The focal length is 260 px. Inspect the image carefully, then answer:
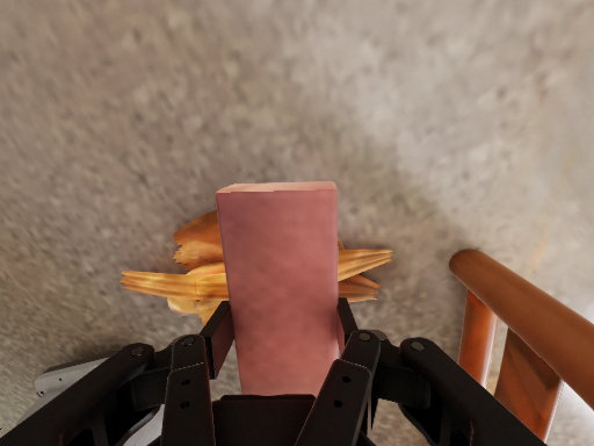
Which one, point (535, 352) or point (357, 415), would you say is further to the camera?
point (535, 352)

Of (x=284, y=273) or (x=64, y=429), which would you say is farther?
(x=284, y=273)

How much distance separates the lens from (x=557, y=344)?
0.155 meters

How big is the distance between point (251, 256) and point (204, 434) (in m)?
0.079

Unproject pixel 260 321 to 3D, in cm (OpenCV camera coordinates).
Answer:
(-2.0, 5.4, 14.5)

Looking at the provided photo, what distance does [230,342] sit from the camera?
0.464ft

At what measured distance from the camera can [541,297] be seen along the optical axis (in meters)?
0.182

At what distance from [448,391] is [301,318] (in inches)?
3.02

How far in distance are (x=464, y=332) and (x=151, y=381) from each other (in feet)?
0.987

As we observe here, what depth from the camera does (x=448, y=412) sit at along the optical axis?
7.8cm

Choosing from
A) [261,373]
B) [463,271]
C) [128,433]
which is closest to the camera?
[128,433]

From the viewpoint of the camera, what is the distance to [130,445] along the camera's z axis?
309 mm

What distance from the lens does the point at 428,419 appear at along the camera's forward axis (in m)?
0.093

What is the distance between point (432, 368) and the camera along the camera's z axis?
8.7 cm

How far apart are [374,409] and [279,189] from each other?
0.097m

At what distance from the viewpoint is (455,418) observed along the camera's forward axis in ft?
0.245

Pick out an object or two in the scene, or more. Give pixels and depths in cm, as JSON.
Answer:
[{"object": "red brick", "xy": [289, 339], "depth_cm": 14.6}, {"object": "long golden husk", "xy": [164, 288], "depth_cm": 29.1}]

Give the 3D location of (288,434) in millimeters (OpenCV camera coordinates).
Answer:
(-2, 55, 68)
